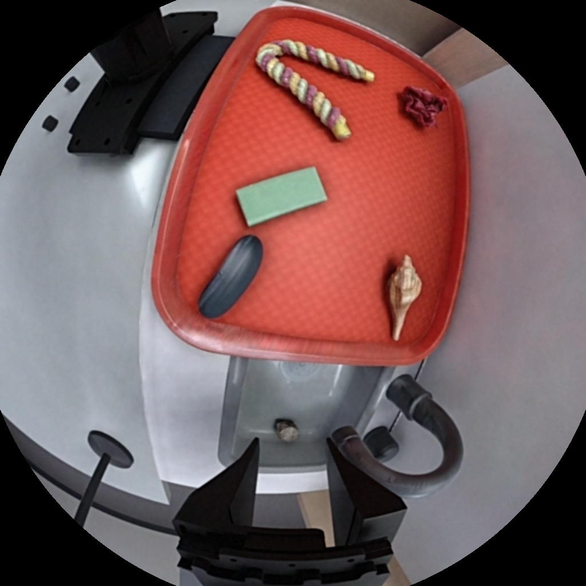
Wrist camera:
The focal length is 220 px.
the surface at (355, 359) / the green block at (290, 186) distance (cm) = 15.4
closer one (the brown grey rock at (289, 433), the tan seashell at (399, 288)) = tan seashell
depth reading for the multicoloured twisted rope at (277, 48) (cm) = 11.0
